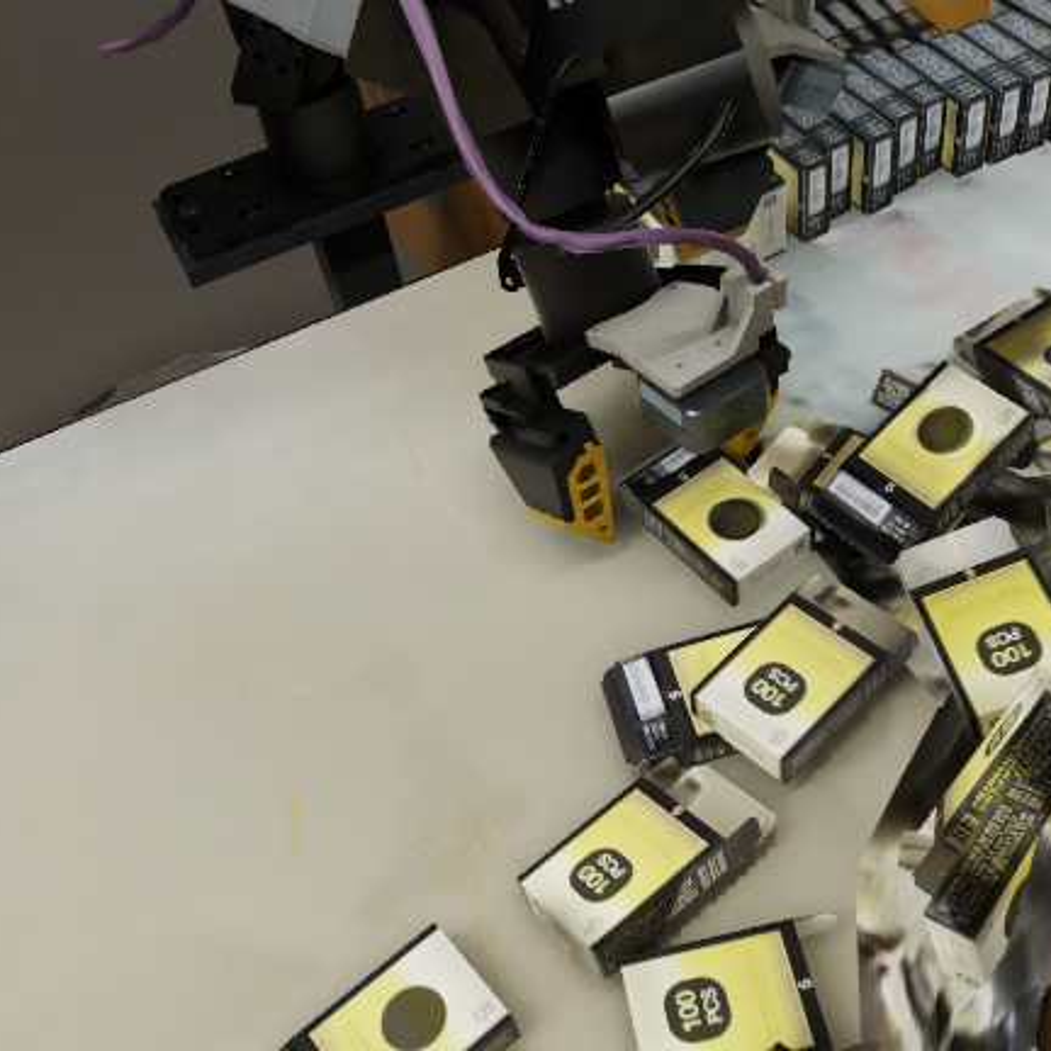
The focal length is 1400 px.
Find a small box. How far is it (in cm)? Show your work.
Position in the image: (692, 499)
Endpoints: (676, 556), (749, 477)
Apparent size = sqrt((749 - 676)^2 + (556 - 477)^2) = 108 px
Actual size: about 5.1 cm
Depth = focal length * actual size / apparent size = 1400 * 5.1 / 108 = 66.1 cm
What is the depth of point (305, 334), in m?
0.788
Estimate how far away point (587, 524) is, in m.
0.631
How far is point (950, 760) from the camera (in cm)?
53.8
